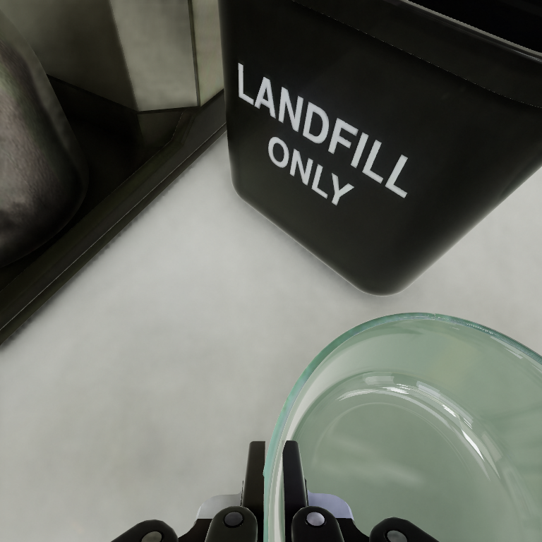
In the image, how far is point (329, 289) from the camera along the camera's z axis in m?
0.228

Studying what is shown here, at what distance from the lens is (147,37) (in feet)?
0.687

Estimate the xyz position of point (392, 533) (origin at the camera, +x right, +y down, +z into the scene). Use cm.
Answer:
(2.8, 6.1, 7.1)

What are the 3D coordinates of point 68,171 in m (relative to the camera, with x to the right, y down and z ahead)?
(-0.136, -0.067, 0.205)

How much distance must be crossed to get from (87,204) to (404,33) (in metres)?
0.226

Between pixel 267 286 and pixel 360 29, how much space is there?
0.509ft

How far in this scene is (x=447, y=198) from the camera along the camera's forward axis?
0.131 m

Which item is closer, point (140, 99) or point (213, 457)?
point (213, 457)

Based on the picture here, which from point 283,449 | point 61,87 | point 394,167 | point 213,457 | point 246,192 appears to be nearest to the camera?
point 283,449

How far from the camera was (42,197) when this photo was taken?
0.617 feet

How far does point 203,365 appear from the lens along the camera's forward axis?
18.9 cm

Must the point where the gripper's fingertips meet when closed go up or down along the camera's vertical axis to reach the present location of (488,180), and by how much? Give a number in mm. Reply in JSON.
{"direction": "up", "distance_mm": 113}

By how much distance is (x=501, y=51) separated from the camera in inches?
3.46

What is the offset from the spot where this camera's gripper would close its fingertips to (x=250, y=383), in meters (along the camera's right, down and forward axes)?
(-0.013, -0.008, 0.066)

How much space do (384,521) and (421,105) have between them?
0.133 m

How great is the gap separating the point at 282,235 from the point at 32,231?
171mm

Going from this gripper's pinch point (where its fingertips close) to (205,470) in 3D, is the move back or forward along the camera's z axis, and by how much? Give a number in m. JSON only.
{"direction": "forward", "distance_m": 0.039}

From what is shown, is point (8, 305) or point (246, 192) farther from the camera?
point (246, 192)

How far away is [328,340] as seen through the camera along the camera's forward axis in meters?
0.207

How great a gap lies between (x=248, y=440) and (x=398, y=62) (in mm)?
190

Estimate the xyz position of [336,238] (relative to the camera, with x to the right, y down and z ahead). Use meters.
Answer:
(0.042, -0.021, 0.195)

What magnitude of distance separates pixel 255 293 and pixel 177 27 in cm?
19.2

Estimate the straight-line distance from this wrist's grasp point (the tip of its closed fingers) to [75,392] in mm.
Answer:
124

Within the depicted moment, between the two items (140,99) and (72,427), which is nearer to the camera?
(72,427)

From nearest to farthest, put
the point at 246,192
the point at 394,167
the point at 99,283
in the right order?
1. the point at 394,167
2. the point at 99,283
3. the point at 246,192

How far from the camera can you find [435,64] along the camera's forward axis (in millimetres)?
101

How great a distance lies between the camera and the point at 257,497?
0.087 m
